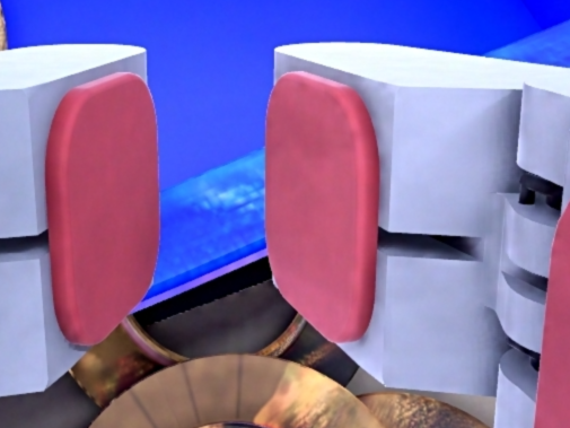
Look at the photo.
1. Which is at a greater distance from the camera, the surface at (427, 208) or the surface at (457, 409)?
surface at (457, 409)
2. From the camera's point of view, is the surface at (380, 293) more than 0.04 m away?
Yep
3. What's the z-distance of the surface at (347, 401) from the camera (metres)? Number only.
0.342
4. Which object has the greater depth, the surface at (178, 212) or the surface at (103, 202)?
surface at (178, 212)
